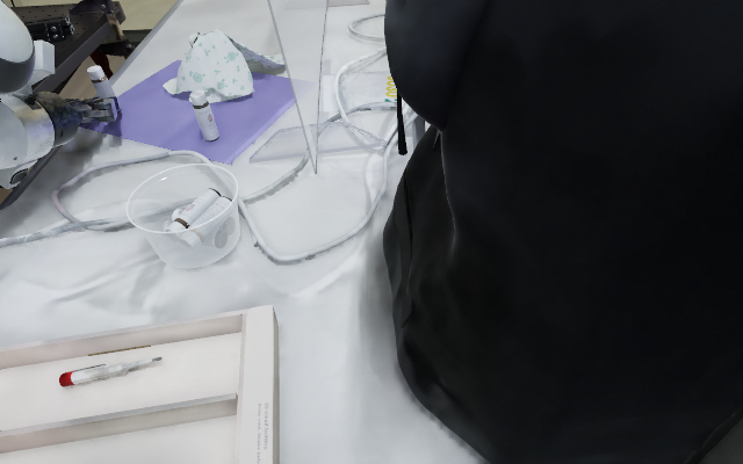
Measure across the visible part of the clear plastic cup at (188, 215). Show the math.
Actual span ≈ 11.6 cm
Opposite edges: (128, 219), (237, 213)
Apparent span = sqrt((237 - 128)^2 + (219 - 213)^2) = 109 px
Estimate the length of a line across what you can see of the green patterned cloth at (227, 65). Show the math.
Actual span ≈ 10.8 cm
Opposite edges: (213, 101), (237, 41)
Apparent span = sqrt((237 - 213)^2 + (101 - 41)^2) = 65 px
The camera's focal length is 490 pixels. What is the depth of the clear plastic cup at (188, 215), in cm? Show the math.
Depth = focal length * actual span / apparent span = 490 * 11.6 / 109 = 52.1 cm
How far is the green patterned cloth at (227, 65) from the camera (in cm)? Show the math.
Depth = focal length * actual span / apparent span = 490 * 10.8 / 65 = 81.4 cm
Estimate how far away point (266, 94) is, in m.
0.850
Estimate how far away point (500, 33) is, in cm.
18.8
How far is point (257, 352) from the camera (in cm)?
44.8
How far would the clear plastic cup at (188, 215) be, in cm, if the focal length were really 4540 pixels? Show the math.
Depth = focal length * actual span / apparent span = 4540 * 11.6 / 109 = 483.2 cm
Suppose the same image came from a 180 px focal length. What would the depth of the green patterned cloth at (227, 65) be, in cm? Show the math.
Depth = focal length * actual span / apparent span = 180 * 10.8 / 65 = 29.9 cm
